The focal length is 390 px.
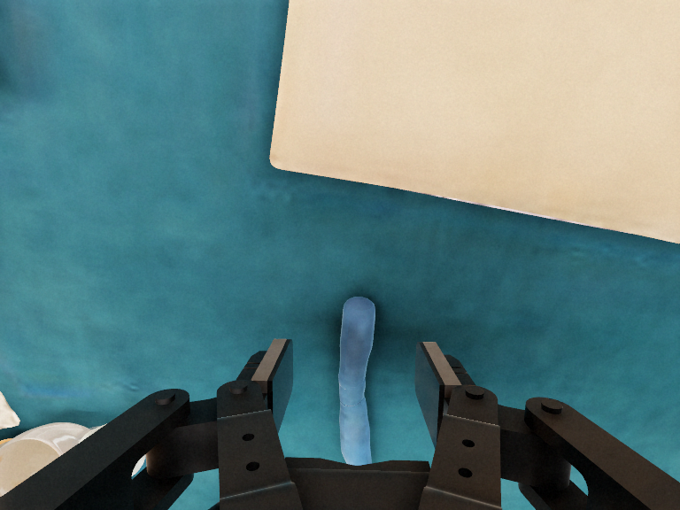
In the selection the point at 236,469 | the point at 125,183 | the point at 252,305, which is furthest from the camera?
the point at 252,305

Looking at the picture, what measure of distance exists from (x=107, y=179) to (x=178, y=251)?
0.142 ft

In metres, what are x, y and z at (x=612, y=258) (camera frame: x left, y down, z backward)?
(-0.126, 0.002, -0.180)

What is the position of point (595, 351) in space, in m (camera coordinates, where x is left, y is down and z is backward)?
(-0.134, 0.051, -0.202)

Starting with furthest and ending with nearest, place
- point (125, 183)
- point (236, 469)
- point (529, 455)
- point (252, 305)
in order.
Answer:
point (252, 305) > point (125, 183) > point (529, 455) > point (236, 469)

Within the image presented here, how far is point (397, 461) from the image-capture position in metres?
0.083

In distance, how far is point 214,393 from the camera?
223mm

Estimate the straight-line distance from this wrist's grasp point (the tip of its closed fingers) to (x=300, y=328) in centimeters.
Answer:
5.8

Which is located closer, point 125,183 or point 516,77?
point 516,77

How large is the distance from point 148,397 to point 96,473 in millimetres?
29

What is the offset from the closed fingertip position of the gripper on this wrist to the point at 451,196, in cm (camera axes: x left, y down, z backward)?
(-4.2, -6.9, -1.5)

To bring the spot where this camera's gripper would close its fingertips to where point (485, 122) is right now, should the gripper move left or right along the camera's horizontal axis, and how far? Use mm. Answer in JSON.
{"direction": "right", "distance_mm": 52}

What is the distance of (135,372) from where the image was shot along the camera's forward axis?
8.59 inches

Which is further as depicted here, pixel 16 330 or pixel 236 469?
pixel 16 330

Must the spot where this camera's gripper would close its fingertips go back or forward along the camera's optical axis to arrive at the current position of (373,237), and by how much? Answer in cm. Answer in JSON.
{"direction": "forward", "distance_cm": 2.9}

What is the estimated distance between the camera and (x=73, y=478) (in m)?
0.075

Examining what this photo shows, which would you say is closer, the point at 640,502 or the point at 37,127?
the point at 640,502

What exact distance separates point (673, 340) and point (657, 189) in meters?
0.089

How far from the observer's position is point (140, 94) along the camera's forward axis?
0.155m

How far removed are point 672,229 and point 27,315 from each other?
31.4 cm

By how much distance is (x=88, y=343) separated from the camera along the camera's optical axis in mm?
210

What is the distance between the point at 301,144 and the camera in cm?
15.7

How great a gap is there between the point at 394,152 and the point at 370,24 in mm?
46

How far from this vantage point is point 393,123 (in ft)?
0.501

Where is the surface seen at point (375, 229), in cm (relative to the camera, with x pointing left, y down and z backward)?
(-1.6, -1.2, -17.7)

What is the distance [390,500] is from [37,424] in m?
0.265

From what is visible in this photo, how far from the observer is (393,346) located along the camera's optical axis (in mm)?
205
